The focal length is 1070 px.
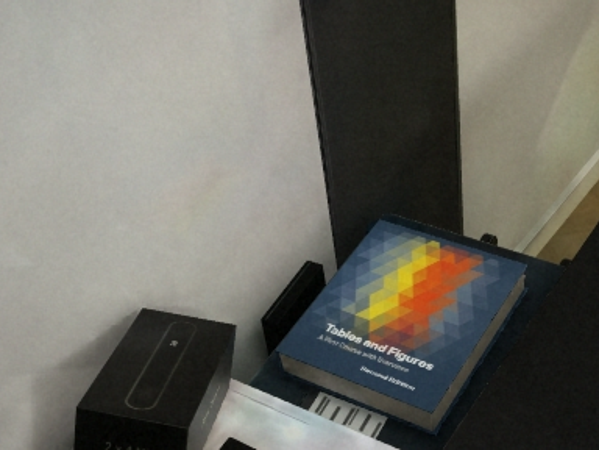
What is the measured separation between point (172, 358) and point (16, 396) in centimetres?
15.1

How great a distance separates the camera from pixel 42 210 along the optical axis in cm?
97.2

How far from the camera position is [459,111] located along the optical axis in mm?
1574

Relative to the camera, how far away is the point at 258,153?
3.959ft

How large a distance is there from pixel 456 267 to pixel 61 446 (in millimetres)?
488

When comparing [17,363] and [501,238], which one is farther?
[501,238]

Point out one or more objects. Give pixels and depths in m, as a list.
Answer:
- blue book (379, 327): 1.210 m
- black box (172, 405): 0.955 m

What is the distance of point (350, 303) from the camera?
4.085 feet

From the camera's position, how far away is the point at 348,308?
1.24m

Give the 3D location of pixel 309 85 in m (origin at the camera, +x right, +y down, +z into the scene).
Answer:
(0.012, -0.162, 1.243)

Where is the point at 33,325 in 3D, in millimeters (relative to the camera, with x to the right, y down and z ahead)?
(-249, 94, 1012)

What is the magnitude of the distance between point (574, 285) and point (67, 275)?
1.546ft

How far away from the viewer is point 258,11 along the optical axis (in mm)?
1122

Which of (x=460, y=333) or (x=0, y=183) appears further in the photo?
(x=460, y=333)

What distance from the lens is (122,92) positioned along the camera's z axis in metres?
1.00

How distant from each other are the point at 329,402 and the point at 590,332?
41.3cm

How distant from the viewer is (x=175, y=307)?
1179mm

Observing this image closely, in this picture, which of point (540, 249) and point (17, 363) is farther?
point (540, 249)
